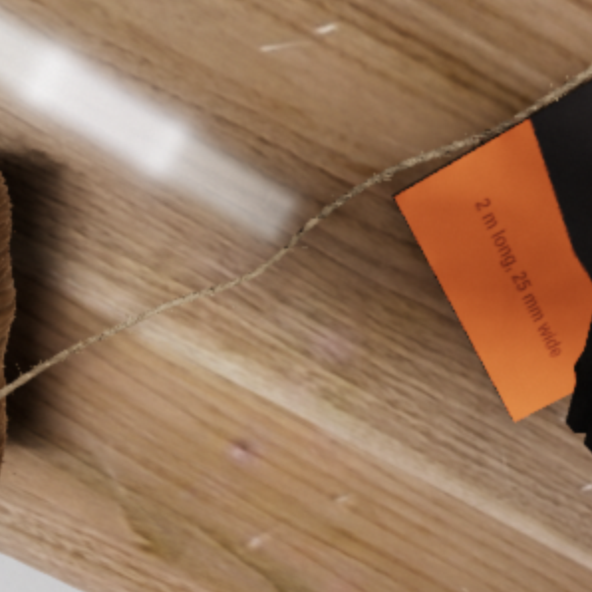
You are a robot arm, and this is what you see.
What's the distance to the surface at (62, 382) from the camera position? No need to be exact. ~19 cm
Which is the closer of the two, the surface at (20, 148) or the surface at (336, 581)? The surface at (20, 148)
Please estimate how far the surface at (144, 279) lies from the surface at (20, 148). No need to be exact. ~6 cm
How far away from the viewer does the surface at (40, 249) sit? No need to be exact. ~18 cm
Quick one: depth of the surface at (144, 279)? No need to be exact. ~18 cm
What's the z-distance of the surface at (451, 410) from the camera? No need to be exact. ~21 cm
